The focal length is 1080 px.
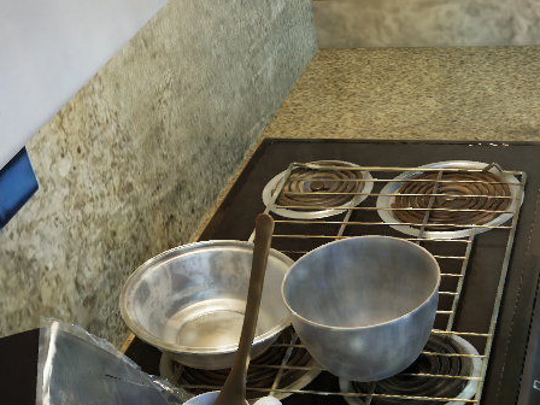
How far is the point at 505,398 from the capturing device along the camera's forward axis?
1.294m

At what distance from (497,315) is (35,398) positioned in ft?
2.299

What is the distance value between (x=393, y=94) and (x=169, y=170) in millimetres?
599

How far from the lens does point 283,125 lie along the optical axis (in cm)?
207.0

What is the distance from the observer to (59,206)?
1398mm

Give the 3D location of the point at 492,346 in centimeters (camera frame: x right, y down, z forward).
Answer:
(29.0, 18.8, 138.5)

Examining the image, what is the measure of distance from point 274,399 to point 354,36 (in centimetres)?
124.1

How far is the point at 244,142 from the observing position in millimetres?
1971

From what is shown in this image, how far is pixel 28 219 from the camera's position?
1333 millimetres

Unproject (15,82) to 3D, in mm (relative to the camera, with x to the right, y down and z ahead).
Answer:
(-172, -81, 769)

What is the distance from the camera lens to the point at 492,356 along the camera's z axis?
4.489 ft

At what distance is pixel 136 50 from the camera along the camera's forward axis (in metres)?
1.581

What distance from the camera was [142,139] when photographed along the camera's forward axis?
1604mm

